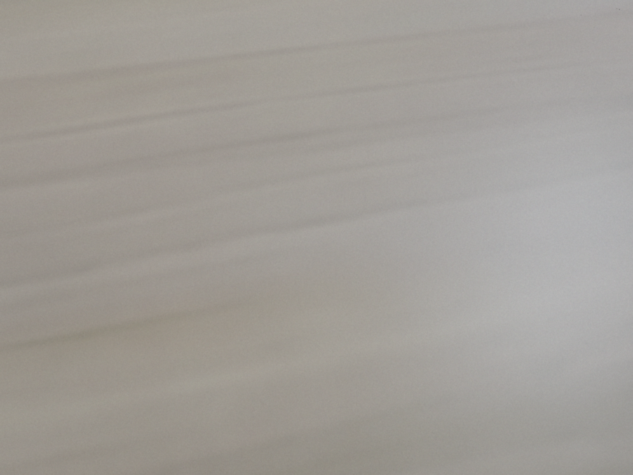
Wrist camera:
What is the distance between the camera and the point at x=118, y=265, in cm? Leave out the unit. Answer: 28.6
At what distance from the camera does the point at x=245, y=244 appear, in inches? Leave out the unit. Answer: 11.6
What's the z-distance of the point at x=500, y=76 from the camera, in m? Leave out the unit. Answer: 0.359
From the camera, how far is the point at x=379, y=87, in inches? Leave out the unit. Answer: 13.8
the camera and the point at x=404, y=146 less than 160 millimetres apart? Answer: No.
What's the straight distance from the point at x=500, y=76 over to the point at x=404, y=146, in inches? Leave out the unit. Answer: 3.0
